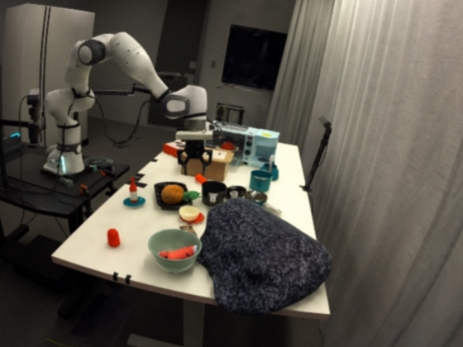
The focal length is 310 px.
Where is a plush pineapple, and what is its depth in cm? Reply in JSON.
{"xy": [174, 192], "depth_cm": 124.5}
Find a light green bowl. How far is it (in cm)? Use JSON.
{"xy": [173, 237], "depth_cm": 95.7}
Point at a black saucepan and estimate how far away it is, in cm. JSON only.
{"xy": [212, 187], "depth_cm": 139.2}
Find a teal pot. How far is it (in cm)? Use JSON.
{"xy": [264, 178], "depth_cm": 151.1}
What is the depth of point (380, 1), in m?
1.52
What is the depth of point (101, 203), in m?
2.53
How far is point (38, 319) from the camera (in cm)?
125.1
